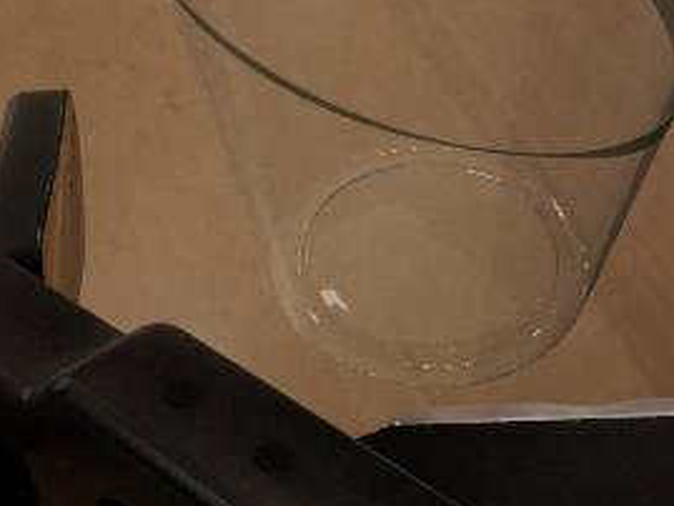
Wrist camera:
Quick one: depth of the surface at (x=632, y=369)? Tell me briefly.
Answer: 19.1 cm, roughly.
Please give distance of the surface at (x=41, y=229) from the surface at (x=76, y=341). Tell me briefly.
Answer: 2.2 cm
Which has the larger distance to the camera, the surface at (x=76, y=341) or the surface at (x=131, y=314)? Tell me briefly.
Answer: Looks like the surface at (x=131, y=314).
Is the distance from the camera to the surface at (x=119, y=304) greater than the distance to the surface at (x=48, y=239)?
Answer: yes
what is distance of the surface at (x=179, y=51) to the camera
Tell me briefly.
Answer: Its depth is about 24.1 cm.
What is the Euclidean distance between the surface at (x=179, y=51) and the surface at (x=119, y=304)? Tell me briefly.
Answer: I get 6.2 cm.
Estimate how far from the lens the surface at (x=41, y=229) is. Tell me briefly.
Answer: The surface at (x=41, y=229) sits about 11.4 cm away.
